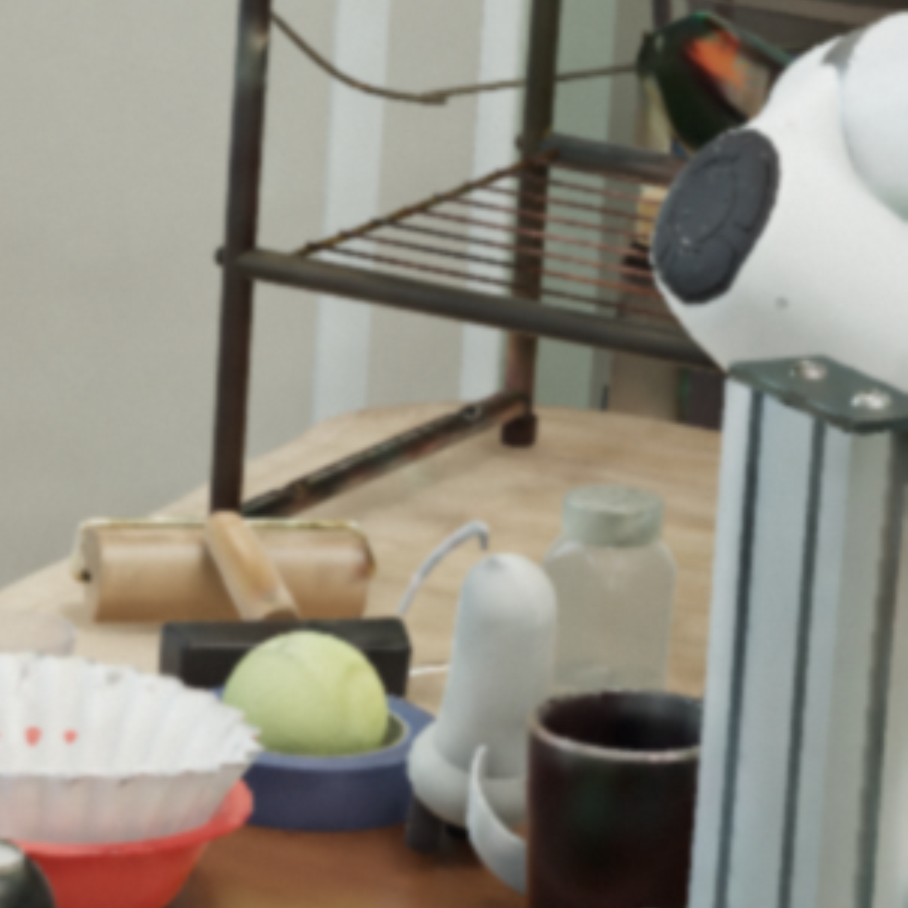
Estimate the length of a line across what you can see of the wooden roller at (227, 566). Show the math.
Real span: about 12.8 cm
Edges: (72, 571), (375, 562)
Apparent span = sqrt((375 - 72)^2 + (571 - 562)^2) = 303 px
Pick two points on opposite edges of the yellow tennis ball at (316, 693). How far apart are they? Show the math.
Real span: about 6.3 cm
Edges: (222, 693), (384, 693)
Apparent span = 384 - 222 = 162 px
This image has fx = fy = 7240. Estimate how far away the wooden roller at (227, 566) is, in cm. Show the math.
Distance = focal length * real span / apparent span = 7240 * 12.8 / 303 = 305.8 cm
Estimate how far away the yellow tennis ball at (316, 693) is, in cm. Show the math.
Distance = focal length * real span / apparent span = 7240 * 6.3 / 162 = 281.6 cm
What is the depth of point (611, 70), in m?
3.830
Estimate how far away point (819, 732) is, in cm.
244.5
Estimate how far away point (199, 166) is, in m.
4.502
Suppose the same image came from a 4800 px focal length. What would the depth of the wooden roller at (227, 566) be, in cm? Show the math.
Distance = focal length * real span / apparent span = 4800 * 12.8 / 303 = 202.8 cm
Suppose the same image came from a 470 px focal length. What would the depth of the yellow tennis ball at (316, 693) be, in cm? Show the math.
Distance = focal length * real span / apparent span = 470 * 6.3 / 162 = 18.3 cm
